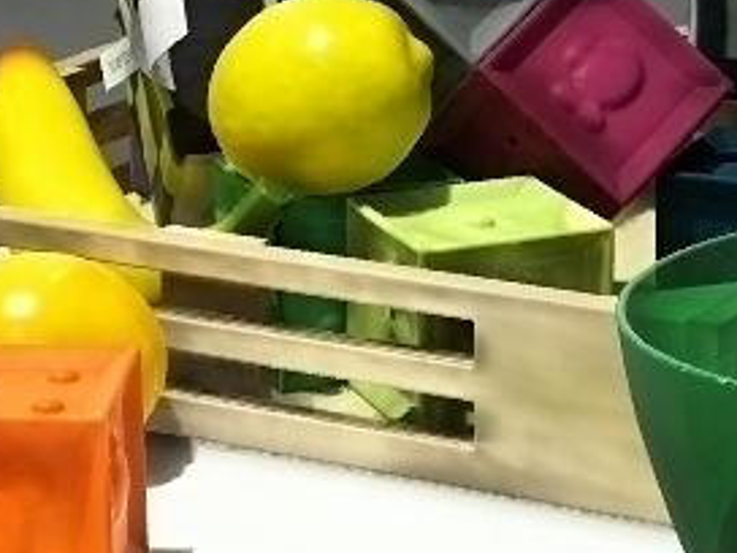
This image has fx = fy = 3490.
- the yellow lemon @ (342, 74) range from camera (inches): 35.2
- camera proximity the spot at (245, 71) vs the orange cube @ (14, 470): orange cube @ (14, 470)
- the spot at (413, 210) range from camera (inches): 36.0
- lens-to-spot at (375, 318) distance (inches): 36.0
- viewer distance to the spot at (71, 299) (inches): 33.9
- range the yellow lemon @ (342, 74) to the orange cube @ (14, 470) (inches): 6.8
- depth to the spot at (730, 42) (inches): 39.0
